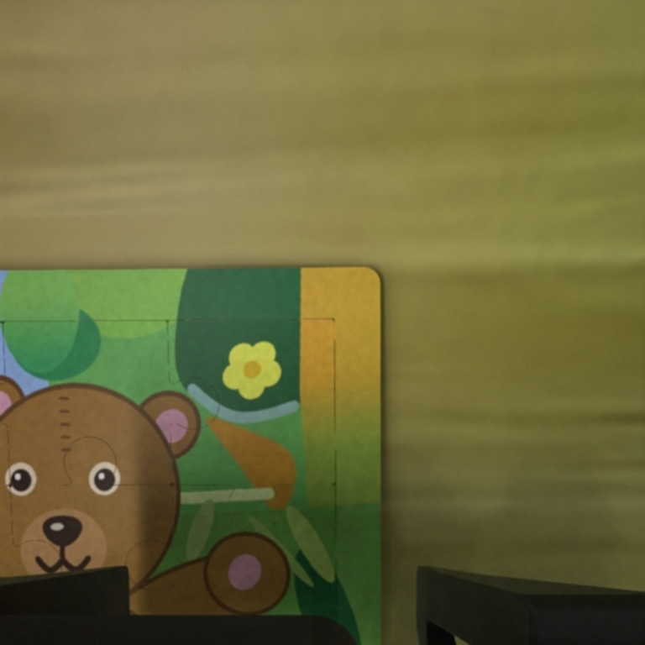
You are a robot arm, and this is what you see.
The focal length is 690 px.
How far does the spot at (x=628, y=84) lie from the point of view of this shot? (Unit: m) 0.169
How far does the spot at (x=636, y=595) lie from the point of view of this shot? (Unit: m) 0.085
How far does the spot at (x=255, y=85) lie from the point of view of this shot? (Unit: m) 0.171
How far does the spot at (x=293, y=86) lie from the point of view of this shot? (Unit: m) 0.171
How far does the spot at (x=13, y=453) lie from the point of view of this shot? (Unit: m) 0.174
